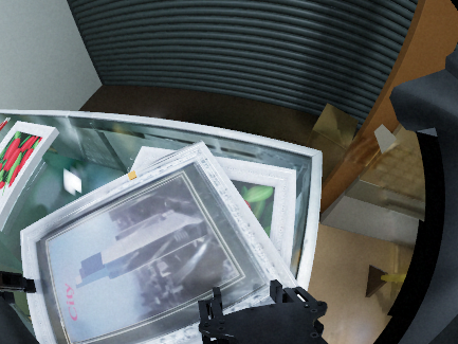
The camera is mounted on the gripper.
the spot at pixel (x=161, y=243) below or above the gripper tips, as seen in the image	above
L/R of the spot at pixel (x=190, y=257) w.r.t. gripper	left
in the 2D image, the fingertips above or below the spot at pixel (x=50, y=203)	below
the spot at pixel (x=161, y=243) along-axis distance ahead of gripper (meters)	0.073
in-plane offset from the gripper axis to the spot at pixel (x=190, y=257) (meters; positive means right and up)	-0.053, 0.020
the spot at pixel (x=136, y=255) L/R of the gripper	left
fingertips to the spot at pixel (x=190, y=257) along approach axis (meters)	0.061
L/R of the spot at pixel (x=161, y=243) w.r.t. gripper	left
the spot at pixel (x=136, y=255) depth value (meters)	0.249
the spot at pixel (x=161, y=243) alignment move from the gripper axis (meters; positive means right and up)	-0.091, 0.034
